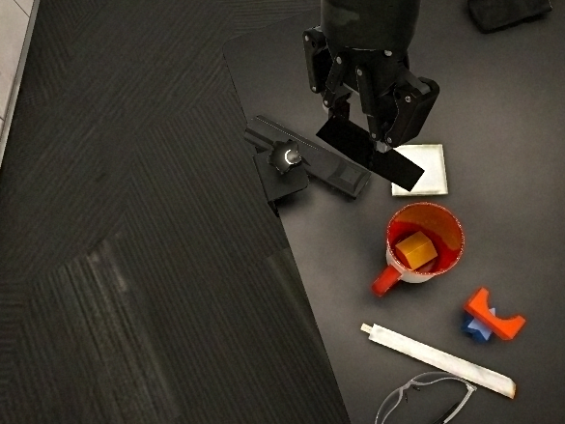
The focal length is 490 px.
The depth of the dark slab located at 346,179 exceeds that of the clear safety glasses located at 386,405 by 0.097 meters.
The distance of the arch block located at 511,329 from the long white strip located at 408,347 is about 0.130 meters.
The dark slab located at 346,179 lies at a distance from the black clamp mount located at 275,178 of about 0.102 meters.
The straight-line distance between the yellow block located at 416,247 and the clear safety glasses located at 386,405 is 0.202 meters.
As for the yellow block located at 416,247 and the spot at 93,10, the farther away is the spot at 93,10.
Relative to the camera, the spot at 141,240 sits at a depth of 1.653 meters.
